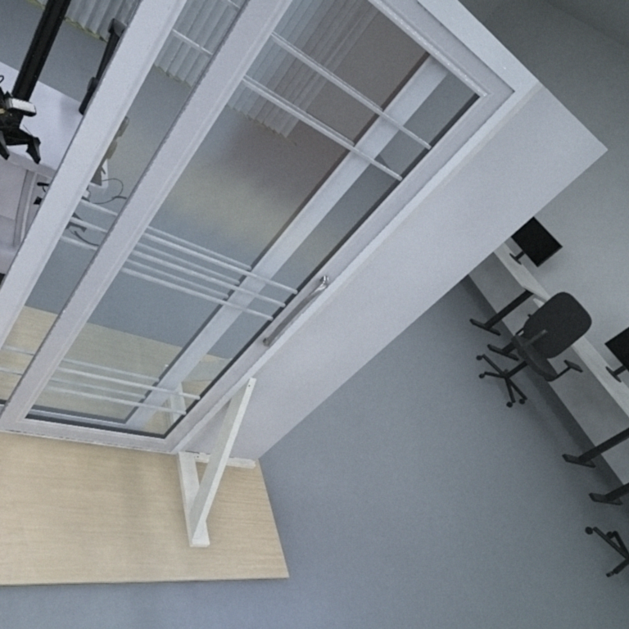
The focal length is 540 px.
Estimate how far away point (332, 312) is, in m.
1.92
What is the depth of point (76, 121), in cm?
229.8
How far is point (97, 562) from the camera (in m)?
1.88
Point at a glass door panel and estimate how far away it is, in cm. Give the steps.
Pixel: (145, 336)
Endpoints: (12, 429), (420, 3)
Apparent span = sqrt((420 - 12)^2 + (429 - 3)^2) = 590 px
Physical span ≈ 184.6 cm
Distance = focal length * physical span / apparent span = 540 * 184.6 / 590 = 169.0 cm
